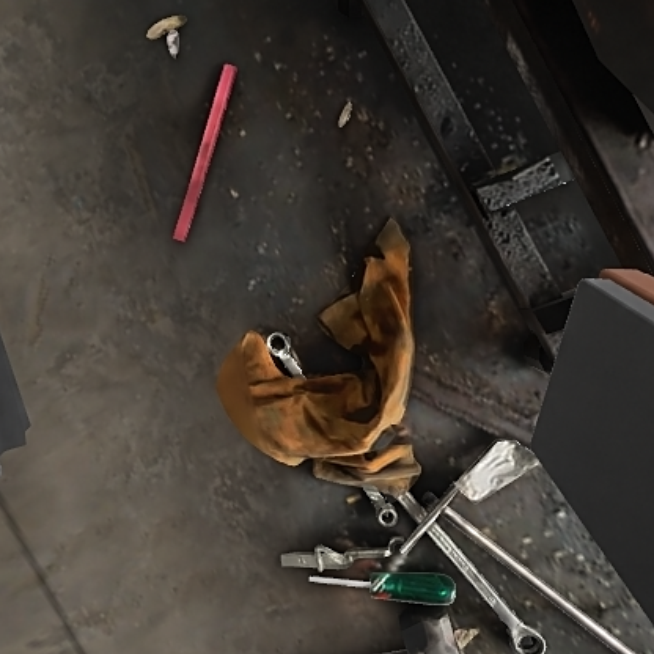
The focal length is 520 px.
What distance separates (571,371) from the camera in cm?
6.7

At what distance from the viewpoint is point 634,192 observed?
0.770 ft

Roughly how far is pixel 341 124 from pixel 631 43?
30.2 cm

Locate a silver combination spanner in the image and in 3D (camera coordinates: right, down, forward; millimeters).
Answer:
[489, 593], at (146, 250, 502)

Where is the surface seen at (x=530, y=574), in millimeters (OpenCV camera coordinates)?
(180, 227, 497)

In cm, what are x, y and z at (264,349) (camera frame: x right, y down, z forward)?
(-6.3, 2.2, 48.4)

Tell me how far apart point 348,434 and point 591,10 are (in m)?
0.35

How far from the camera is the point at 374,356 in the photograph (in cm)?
47.4

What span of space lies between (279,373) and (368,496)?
0.14m

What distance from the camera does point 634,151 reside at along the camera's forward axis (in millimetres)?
233

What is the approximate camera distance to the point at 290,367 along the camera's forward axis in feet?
1.59

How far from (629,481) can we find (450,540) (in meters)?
0.49

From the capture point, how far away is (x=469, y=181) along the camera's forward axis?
40.7cm

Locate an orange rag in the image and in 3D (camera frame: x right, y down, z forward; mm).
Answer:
(354, 436), at (20, 99, 470)

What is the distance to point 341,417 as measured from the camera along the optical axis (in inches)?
18.40

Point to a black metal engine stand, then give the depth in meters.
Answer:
(640,192), 0.235 meters

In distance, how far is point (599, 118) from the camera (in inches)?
9.15
